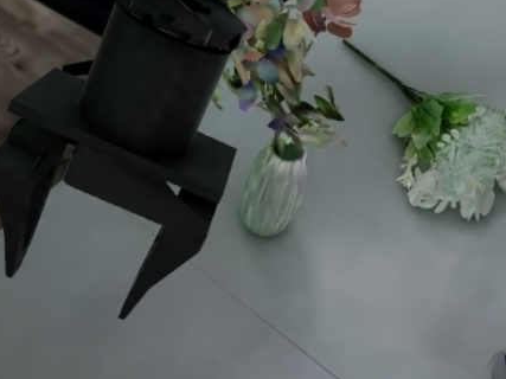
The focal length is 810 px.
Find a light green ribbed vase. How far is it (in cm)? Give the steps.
Pixel: (263, 216)
Edges: (246, 180), (301, 194)
Apparent size = √((301 - 246)² + (194 - 180)²) = 57 px
Actual size ≈ 5.6 cm
Distance from the camera = focal length · actual size / apparent size = 810 · 5.6 / 57 = 79.6 cm
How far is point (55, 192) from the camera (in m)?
0.821
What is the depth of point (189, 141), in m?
0.386
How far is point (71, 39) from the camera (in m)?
1.918
